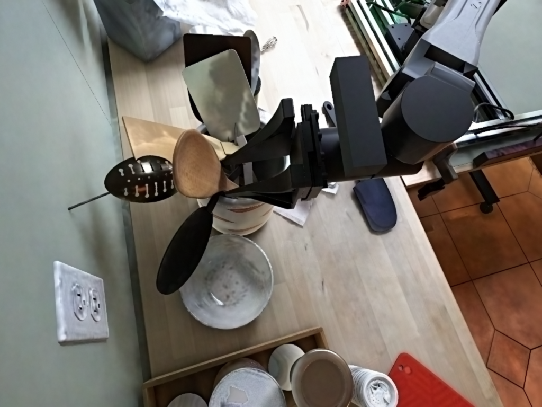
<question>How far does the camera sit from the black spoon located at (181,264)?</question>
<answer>around 386 millimetres</answer>
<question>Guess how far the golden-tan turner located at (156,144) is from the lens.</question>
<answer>around 378 millimetres</answer>
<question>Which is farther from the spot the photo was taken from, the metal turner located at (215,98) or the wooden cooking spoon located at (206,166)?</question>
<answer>the metal turner</answer>
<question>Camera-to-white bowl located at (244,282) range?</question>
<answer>around 539 millimetres</answer>
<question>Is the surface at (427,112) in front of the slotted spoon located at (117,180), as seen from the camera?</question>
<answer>yep</answer>
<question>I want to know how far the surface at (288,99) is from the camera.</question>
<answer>around 294 millimetres</answer>
